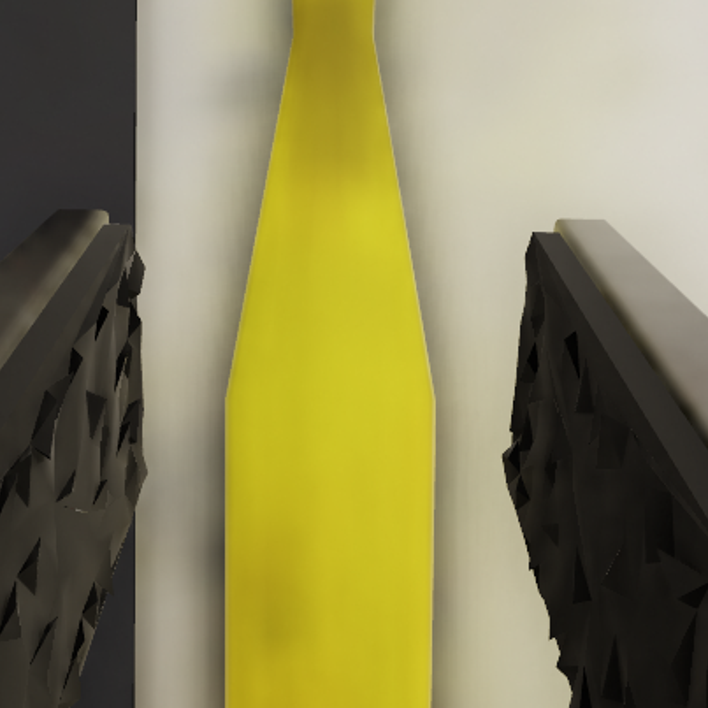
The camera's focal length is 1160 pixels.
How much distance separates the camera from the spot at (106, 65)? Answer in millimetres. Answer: Approximately 141mm.
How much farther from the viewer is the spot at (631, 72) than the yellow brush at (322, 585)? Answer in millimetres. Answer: Approximately 31mm.
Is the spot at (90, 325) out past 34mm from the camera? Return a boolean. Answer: True
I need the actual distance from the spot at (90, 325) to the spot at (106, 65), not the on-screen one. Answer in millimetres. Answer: Approximately 78mm.
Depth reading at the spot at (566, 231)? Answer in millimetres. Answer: Approximately 87mm.
